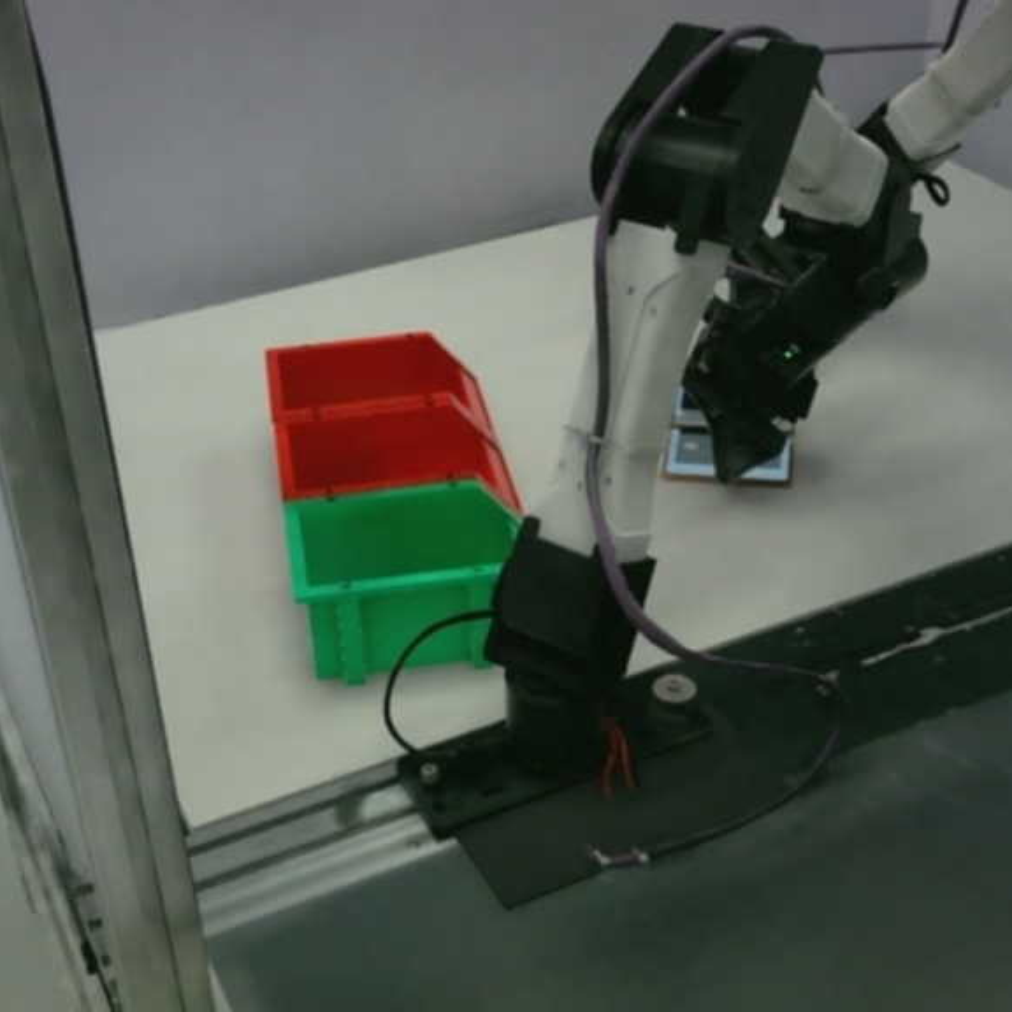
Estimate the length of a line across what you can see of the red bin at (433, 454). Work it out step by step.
Physical size ≈ 18.2 cm
Edges: (276, 443), (505, 461)
Apparent size = √((505 − 276)² + (461 − 443)²) = 230 px
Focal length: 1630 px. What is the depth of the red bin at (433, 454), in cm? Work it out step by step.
Depth = focal length × physical size / apparent size = 1630 × 18.2 / 230 = 129.0 cm
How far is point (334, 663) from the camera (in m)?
1.115
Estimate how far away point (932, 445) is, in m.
1.349
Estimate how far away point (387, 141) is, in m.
1.698
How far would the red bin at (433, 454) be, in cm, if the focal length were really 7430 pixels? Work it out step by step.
Depth = focal length × physical size / apparent size = 7430 × 18.2 / 230 = 587.9 cm
